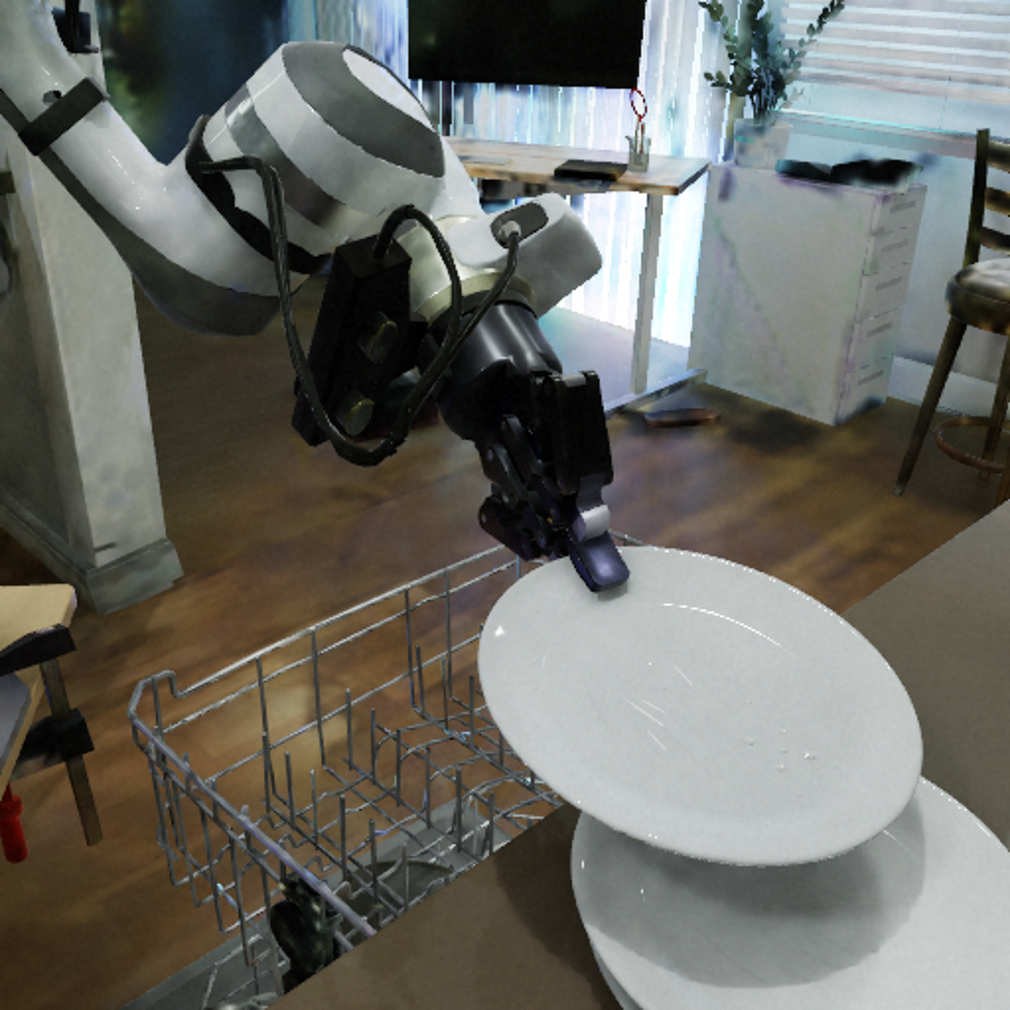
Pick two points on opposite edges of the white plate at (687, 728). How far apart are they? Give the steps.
True size: about 19.8 cm
Edges: (481, 633), (918, 779)
Size in pixels = sqrt((918 - 481)^2 + (779 - 633)^2) = 461 px
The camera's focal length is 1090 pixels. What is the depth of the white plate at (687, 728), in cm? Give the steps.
Depth = focal length * true size / size in pixels = 1090 * 19.8 / 461 = 46.8 cm
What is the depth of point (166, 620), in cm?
233.3
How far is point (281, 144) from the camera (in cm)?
56.1
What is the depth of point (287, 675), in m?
2.168
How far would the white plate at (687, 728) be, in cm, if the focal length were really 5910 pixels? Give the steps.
Depth = focal length * true size / size in pixels = 5910 * 19.8 / 461 = 253.8 cm
